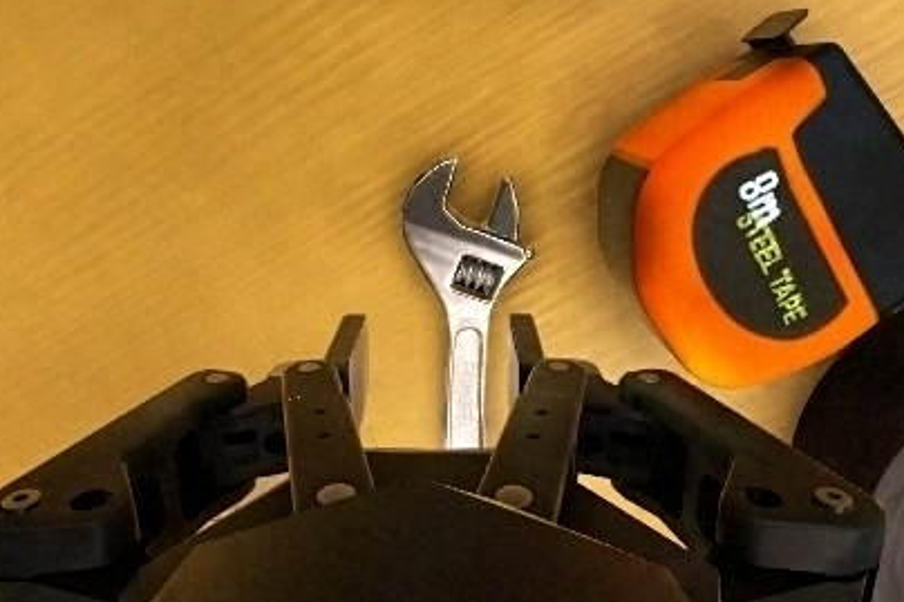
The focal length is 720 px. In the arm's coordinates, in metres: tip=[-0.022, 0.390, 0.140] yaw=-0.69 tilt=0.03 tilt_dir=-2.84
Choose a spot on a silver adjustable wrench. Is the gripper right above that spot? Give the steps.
Silver adjustable wrench: at (439, 245)
Spot straight below the gripper: (441, 298)
Gap right in the picture ≈ 0.001 m
Gap up in the picture ≈ 0.021 m
Picture right, in the arm's axes = (cos(yaw), sin(yaw)) = (cos(-0.69), sin(-0.69)) = (0.771, -0.637)
Picture up, in the arm's axes = (-sin(yaw), cos(yaw)) = (0.637, 0.771)
Move = gap right × picture right + gap up × picture up = 0.001 × (0.771, -0.637) + 0.021 × (0.637, 0.771) = (0.014, 0.016) m
Goal = tip + move = (-0.022, 0.390) + (0.014, 0.016) = (-0.008, 0.406) m
Length of the move = √(0.014² + 0.016²) = 0.021 m
Lined up (within 0.02 m)? 0.021 ≥ 0.02, so no
